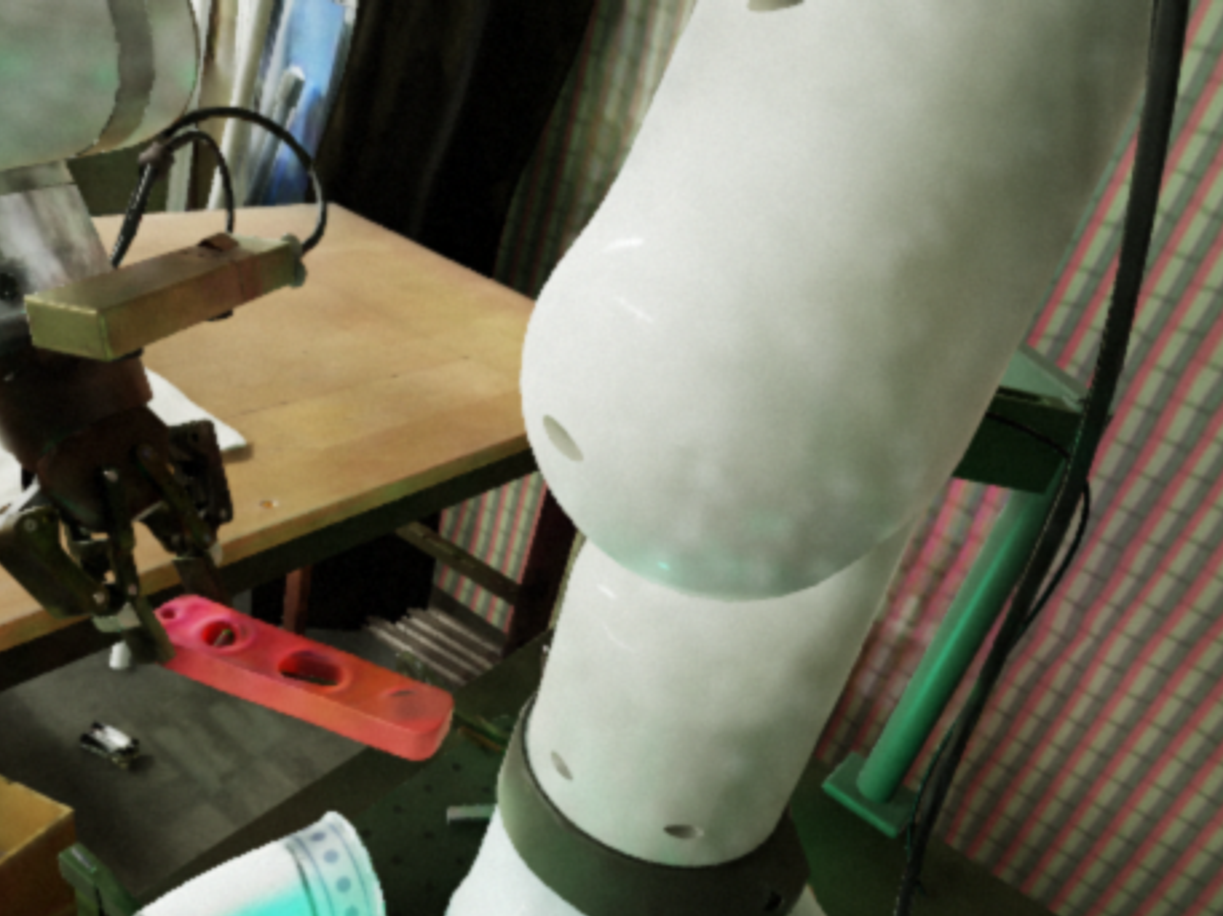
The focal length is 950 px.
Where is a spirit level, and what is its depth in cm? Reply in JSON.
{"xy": [410, 724], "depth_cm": 47.7}
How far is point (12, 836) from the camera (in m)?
1.192
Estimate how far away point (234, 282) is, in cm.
43.5
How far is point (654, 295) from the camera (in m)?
0.189
